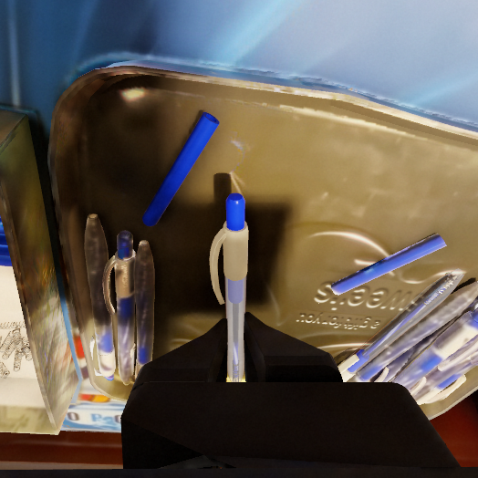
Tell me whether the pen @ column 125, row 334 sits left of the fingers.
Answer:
Yes
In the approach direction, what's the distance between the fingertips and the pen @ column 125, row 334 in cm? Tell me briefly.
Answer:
Looks like 1.8 cm.
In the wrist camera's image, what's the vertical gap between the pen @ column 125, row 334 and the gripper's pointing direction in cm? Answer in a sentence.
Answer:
Shift 1.6 cm down to line up.
